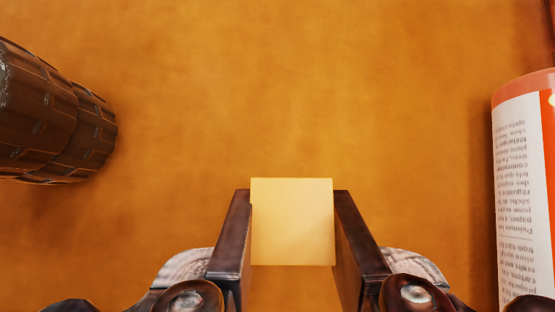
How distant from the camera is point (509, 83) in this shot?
13.0cm

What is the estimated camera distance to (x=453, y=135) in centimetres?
15.0

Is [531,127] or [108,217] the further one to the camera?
[108,217]

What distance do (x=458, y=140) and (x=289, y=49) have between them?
0.398 feet

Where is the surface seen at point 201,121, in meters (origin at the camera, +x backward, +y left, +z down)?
(-0.152, 0.047, -0.022)

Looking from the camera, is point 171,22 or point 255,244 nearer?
point 255,244

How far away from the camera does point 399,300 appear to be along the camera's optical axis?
0.041 metres

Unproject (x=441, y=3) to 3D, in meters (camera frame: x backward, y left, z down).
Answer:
(-0.168, -0.114, -0.106)

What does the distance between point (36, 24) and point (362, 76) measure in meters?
0.225

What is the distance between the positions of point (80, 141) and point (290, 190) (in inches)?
4.59

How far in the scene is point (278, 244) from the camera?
70 millimetres

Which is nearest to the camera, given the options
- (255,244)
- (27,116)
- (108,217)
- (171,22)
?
(255,244)

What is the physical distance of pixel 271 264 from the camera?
0.226 feet

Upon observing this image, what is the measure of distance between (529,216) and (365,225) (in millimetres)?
105

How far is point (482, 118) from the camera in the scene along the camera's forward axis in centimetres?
15.3

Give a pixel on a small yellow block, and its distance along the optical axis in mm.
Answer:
(300, 205), 72 mm

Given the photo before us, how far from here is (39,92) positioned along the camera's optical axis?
100mm

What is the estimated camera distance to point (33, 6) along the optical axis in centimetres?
16.9
